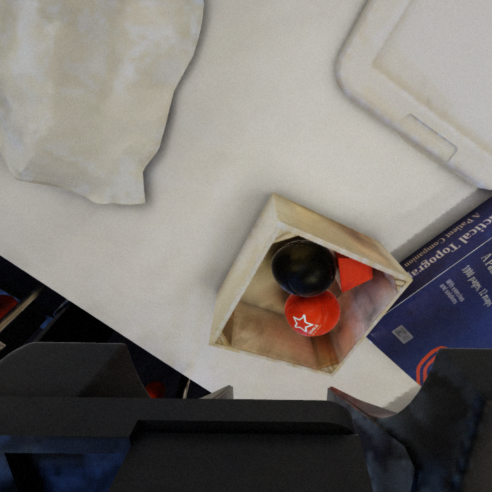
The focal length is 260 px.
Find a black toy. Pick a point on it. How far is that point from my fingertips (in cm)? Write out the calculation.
Where the fingertips would meet: pixel (280, 393), depth ≈ 13.9 cm
Black toy: pixel (298, 258), depth ≈ 22.2 cm
Forward = object depth - fingertip depth = 22.2 - 13.9 = 8.3 cm
Right of the fingertips ≈ 1.4 cm
Down from the fingertips ≈ -5.7 cm
Distance = √(forward² + right² + down²) = √(8.3² + 1.4² + (-5.7)²) = 10.2 cm
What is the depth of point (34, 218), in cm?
22.7
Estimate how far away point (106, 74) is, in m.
0.182
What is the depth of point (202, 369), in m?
0.326
